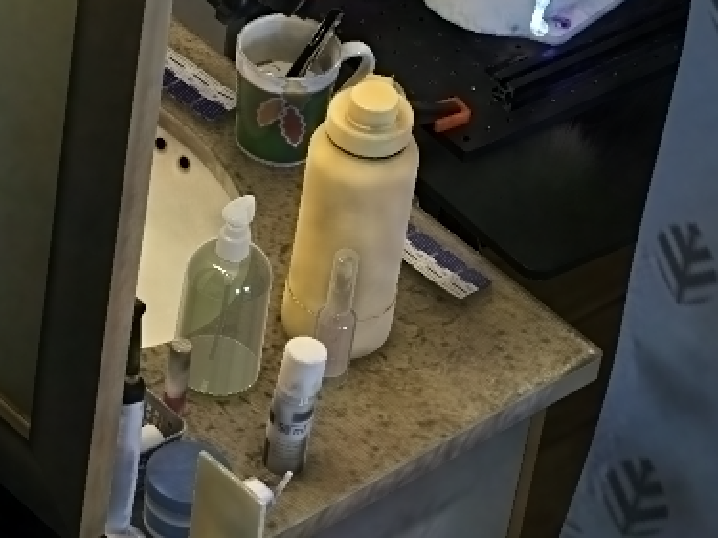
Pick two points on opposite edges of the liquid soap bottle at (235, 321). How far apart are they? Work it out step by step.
Actual size ≈ 7.2 cm
Opposite edges: (178, 313), (266, 326)
Size in the image = √((266 - 178)² + (326 - 313)²) = 89 px
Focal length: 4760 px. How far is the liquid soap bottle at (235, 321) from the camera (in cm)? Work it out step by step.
Depth = focal length · actual size / size in the image = 4760 · 7.2 / 89 = 385.1 cm
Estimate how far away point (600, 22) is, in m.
4.375
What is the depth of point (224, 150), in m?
4.183
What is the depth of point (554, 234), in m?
4.149
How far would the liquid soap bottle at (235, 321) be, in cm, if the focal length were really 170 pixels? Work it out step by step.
Depth = focal length · actual size / size in the image = 170 · 7.2 / 89 = 13.8 cm
